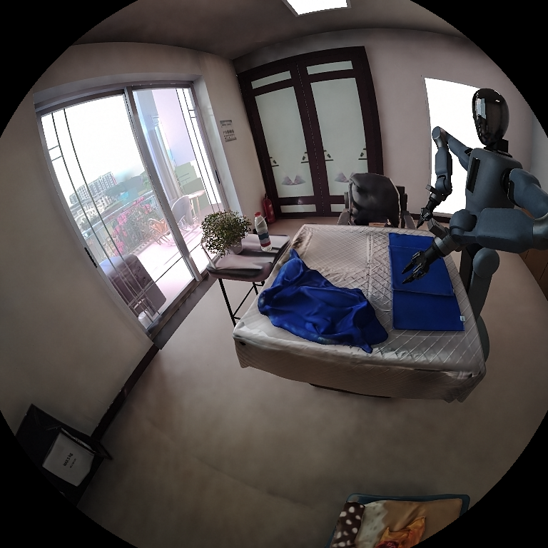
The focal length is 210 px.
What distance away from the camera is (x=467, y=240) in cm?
41.8

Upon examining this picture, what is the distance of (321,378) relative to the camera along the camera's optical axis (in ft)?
2.289

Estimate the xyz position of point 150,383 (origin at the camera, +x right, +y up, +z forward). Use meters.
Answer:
(-1.034, -0.920, 1.395)

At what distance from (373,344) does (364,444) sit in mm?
776

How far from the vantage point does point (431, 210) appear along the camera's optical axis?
88.0cm

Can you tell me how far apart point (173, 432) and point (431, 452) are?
5.352 ft

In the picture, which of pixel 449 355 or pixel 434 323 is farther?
pixel 434 323

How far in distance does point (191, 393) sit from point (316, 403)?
2.927 ft

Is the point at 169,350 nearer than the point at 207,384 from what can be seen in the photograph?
No

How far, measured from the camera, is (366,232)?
3.809 ft

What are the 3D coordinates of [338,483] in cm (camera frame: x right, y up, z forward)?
(34.0, -110.4, 67.9)

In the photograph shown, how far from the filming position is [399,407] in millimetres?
928

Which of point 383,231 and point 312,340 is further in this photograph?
point 383,231

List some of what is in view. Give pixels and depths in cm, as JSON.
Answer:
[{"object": "clear water bottle", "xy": [265, 235], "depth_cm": 114.8}, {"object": "dark jacket", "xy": [378, 198], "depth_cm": 142.4}, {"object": "blue towel", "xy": [437, 307], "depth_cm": 62.4}, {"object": "potted plant", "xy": [235, 245], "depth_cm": 116.5}]

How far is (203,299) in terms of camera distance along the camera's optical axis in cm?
214.5

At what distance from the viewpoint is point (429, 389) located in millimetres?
511

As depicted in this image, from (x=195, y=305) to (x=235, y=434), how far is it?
4.532 ft

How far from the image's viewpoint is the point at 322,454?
0.845 metres
